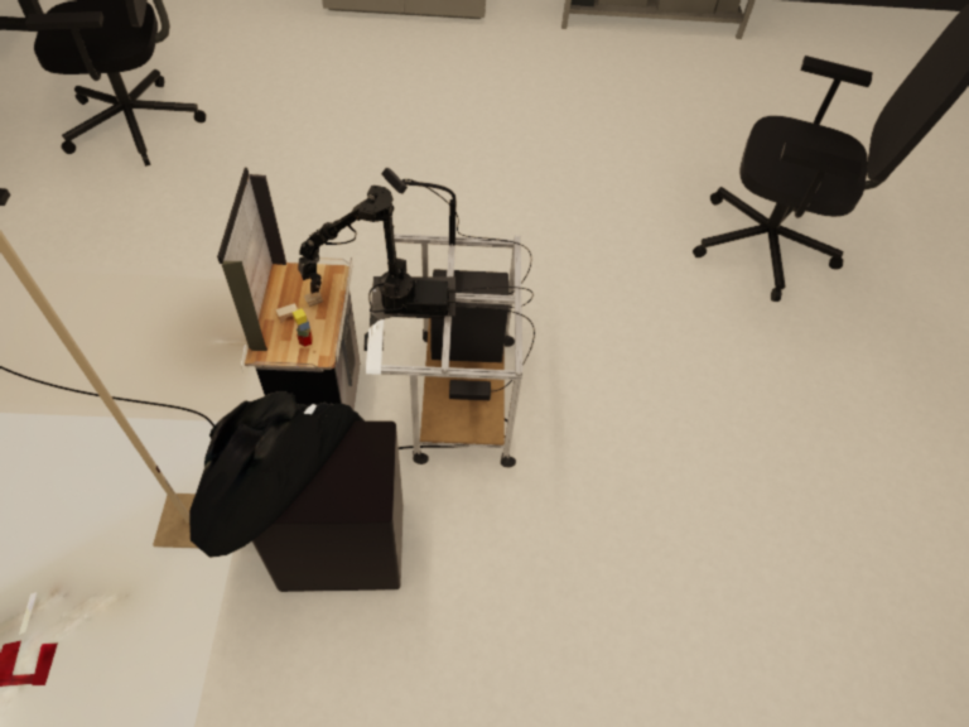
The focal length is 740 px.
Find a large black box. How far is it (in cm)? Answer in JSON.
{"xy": [341, 537], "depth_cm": 194.0}
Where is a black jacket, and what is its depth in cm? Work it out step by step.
Pixel: (247, 444)
Opposite edges: (190, 537), (304, 405)
Size in pixels = sqrt((304 - 190)^2 + (537 - 405)^2) = 174 px
Actual size ≈ 43.4 cm
Distance from the camera = focal length * actual size / size in pixels = 740 * 43.4 / 174 = 184.6 cm
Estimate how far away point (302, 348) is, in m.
2.150
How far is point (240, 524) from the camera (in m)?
1.825
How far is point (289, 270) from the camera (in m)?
2.321
